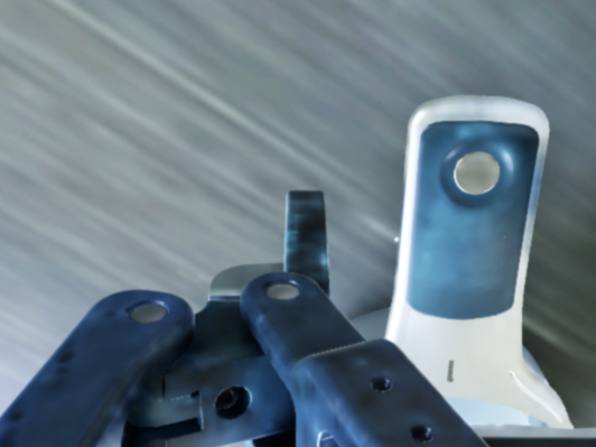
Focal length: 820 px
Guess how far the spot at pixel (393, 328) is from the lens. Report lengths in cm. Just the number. 17.4
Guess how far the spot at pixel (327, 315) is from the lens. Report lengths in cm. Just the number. 11.4
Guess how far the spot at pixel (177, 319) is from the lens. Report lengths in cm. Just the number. 11.3
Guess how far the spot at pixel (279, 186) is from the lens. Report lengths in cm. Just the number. 20.9
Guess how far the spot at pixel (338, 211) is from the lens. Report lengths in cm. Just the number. 21.2
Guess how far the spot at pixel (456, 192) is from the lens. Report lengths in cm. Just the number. 15.8
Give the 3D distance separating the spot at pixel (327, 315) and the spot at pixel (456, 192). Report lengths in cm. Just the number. 5.5
